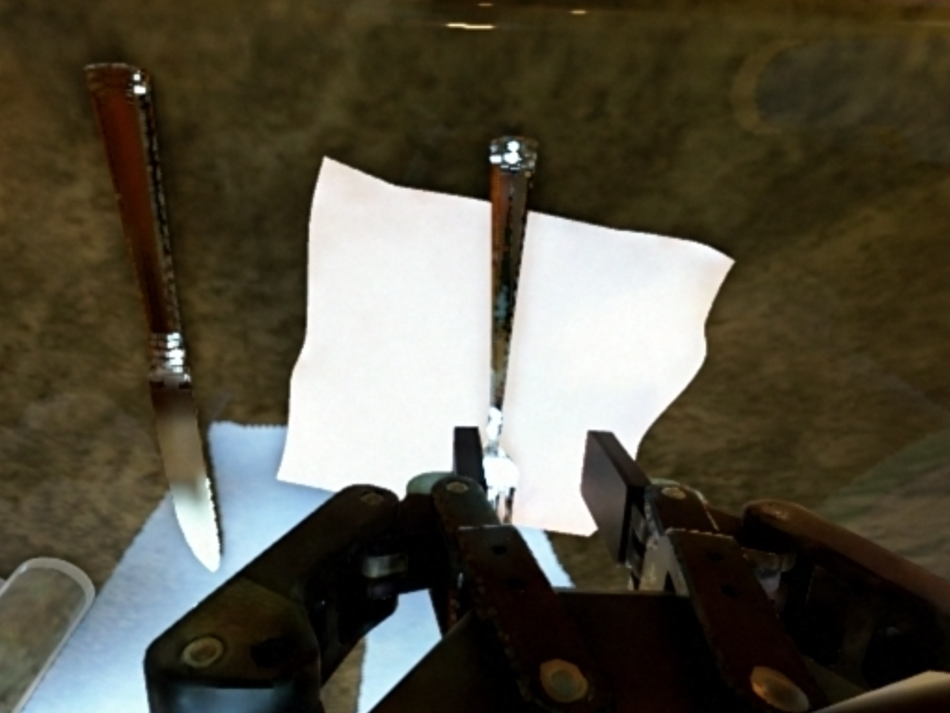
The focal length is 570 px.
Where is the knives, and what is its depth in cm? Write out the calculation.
Location: (181, 425)
Opposite edges: (114, 63), (216, 567)
Span in pixels = √((216 − 114)² + (567 − 63)²) = 514 px
Actual span ≈ 22.5 cm
Distance = focal length × actual span / span in pixels = 570 × 22.5 / 514 = 25.0 cm
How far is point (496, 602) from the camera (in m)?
0.081
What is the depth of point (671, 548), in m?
0.097
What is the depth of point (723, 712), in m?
0.069
